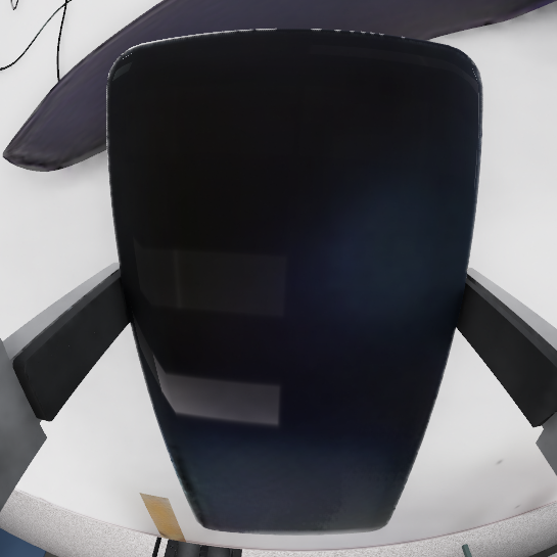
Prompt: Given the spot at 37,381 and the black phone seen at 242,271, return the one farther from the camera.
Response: The black phone seen at 242,271.

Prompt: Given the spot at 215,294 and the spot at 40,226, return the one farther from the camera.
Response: The spot at 40,226.

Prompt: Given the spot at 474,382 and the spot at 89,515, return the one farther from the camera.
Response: The spot at 89,515.

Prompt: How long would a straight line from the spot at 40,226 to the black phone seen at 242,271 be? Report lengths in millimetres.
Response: 103 millimeters.

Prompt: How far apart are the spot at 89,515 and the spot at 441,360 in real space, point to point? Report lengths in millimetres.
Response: 286 millimeters.

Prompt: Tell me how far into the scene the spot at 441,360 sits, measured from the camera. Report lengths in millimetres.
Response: 75 millimeters.

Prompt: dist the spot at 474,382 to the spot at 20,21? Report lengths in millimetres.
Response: 262 millimeters.

